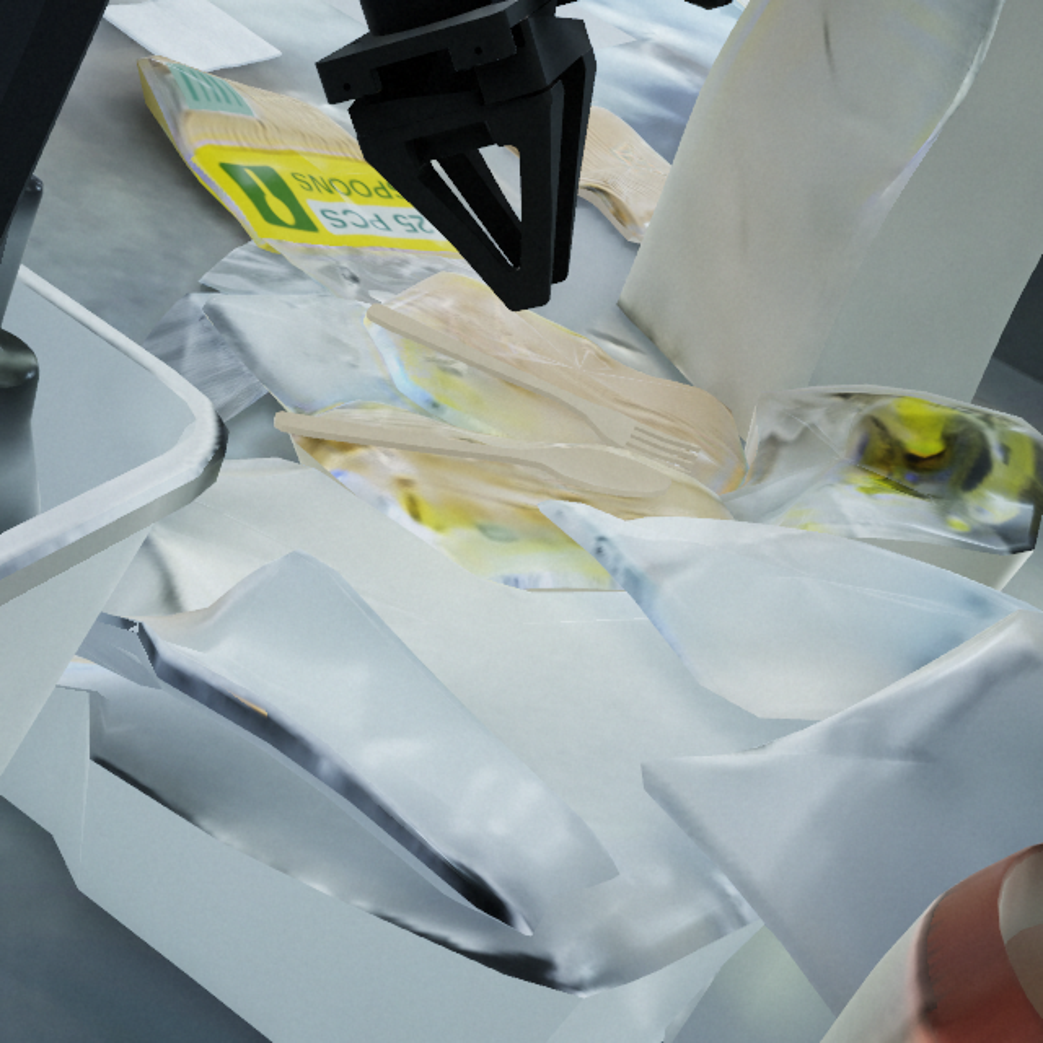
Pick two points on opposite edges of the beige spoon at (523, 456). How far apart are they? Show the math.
Real size ≈ 12.5 cm
Endpoints: (292, 412), (671, 485)
Size in the image = sqrt((671 - 292)^2 + (485 - 412)^2) = 386 px
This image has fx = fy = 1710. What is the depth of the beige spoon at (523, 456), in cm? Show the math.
Distance from the camera = focal length * real size / size in the image = 1710 * 12.5 / 386 = 55.4 cm
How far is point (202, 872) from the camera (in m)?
0.344
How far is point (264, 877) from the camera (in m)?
0.333
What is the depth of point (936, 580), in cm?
46.8
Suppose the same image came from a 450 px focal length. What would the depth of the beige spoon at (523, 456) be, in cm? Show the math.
Distance from the camera = focal length * real size / size in the image = 450 * 12.5 / 386 = 14.6 cm
